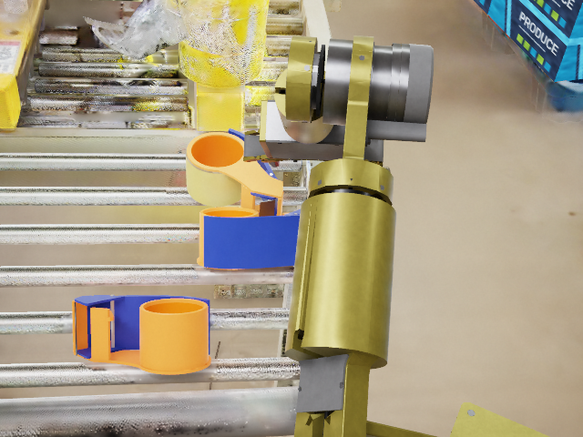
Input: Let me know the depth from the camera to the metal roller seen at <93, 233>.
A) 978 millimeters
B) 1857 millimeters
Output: A
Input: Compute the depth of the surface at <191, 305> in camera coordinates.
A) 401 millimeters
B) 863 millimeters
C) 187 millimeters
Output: B
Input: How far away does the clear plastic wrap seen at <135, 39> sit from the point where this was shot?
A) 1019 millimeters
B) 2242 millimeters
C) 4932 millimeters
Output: A
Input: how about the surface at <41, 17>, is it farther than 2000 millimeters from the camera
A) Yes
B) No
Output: B
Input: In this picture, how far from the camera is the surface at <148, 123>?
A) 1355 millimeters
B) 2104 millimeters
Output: A
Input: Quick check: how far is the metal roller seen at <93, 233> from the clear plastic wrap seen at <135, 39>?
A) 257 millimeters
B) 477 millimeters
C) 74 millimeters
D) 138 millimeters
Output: A
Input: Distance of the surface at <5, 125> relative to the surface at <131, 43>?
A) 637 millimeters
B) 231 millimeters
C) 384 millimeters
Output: B
